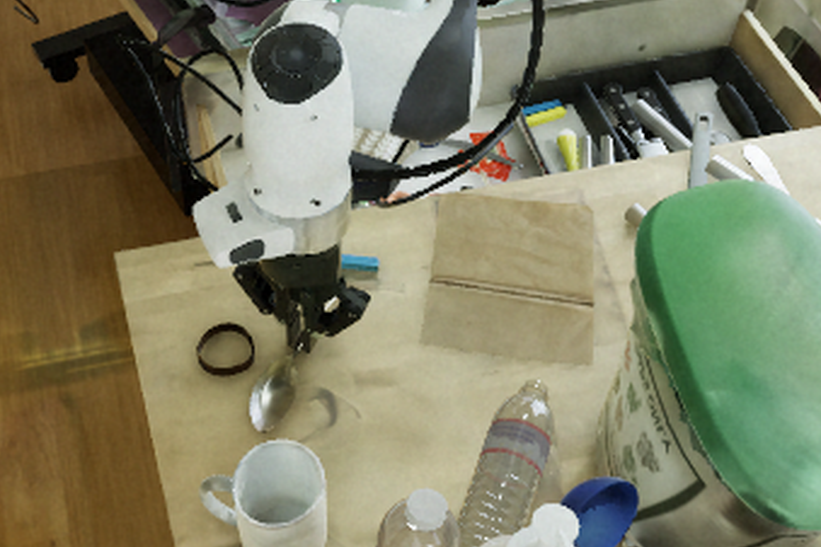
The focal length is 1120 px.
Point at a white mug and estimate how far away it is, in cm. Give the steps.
Pixel: (260, 497)
Opposite edges: (240, 537), (321, 466)
Apparent size = sqrt((321 - 240)**2 + (537 - 466)**2) = 108 px
Physical size ~ 9.0 cm
Depth = focal length * physical size / apparent size = 1120 * 9.0 / 108 = 93.3 cm
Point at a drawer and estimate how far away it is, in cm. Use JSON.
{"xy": [672, 30], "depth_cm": 154.9}
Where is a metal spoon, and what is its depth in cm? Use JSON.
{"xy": [272, 395], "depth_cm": 107.6}
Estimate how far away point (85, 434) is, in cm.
211.5
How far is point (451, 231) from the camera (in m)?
1.20
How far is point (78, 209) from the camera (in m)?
2.45
